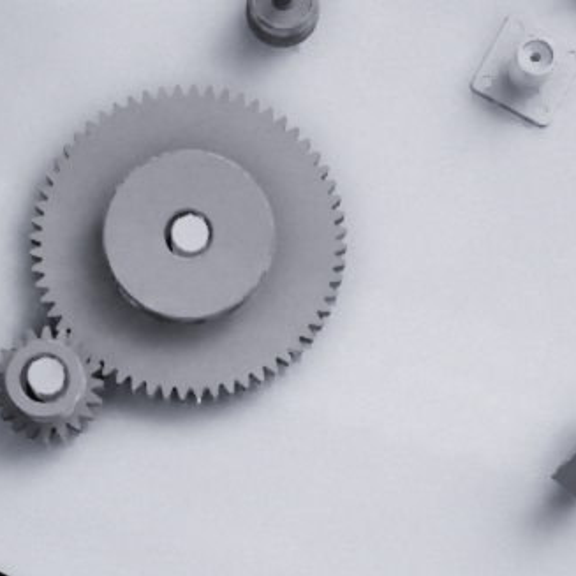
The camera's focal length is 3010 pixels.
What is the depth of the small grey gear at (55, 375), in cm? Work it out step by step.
Actual size: about 1.9 cm
Edges: (13, 419), (81, 350)
Apparent size = sqrt((81 - 13)^2 + (419 - 350)^2) = 97 px
Distance from the camera = focal length * actual size / apparent size = 3010 * 1.9 / 97 = 59.0 cm
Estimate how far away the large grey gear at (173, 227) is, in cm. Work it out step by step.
Actual size: about 6.3 cm
Edges: (74, 132), (302, 350)
Apparent size = sqrt((302 - 74)^2 + (350 - 132)^2) = 315 px
Distance from the camera = focal length * actual size / apparent size = 3010 * 6.3 / 315 = 60.2 cm
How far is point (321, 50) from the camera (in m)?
0.608
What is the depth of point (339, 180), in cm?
60.6
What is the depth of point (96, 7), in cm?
61.2
